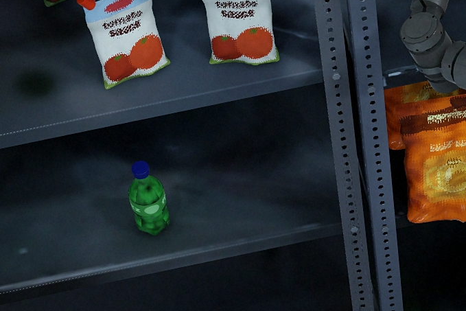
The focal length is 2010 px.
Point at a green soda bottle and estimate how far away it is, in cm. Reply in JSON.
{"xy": [145, 198], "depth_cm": 333.3}
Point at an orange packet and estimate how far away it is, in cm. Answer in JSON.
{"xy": [443, 162], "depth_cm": 332.6}
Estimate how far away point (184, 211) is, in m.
3.443
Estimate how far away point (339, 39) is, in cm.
302.5
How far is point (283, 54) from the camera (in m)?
3.104
